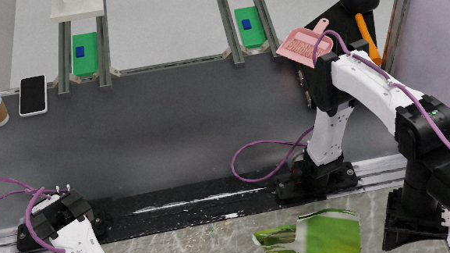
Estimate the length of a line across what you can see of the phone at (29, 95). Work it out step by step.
True size ≈ 7.7 cm
Endpoints: (19, 96), (46, 95)
Apparent size = sqrt((46 - 19)^2 + (96 - 95)^2) = 27 px
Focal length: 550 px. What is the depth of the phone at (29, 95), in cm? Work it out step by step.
Depth = focal length * true size / apparent size = 550 * 7.7 / 27 = 156.9 cm
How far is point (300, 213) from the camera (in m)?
1.324
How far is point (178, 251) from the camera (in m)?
1.274
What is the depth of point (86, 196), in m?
1.365
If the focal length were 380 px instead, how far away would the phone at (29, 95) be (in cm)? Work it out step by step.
Depth = focal length * true size / apparent size = 380 * 7.7 / 27 = 108.4 cm
